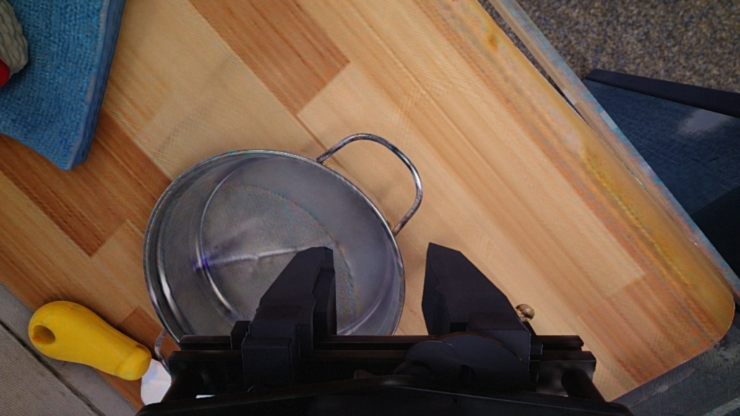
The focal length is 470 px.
Which way, and how far, should the hand shift sideways to be centered on the toy knife?
[A] left by 5 in
[B] right by 5 in
-> A
Along the approach axis only, how far from the fingertips to the surface at [702, 170]?
[A] 12 in
[B] 7 in
[C] 23 in
-> B
So is the surface at [702, 170] left of the fingers, or right of them?
[A] right
[B] left
-> A
Give the along-axis distance from the fingertip plane to the surface at [619, 298]. Give it in inches. Roughly is fine.
-> 1 in
How far left or right of the fingertips is the surface at [619, 298]?
[A] left by 4 in
[B] right by 4 in
-> B
How far laterally do the gripper fingers have to travel to be aligned with the surface at [531, 146]?
[A] left by 2 in
[B] right by 2 in
-> B
If the gripper moves 2.9 in in the direction it points, is it still short of the toy knife, or not?
[A] Yes
[B] No
-> B
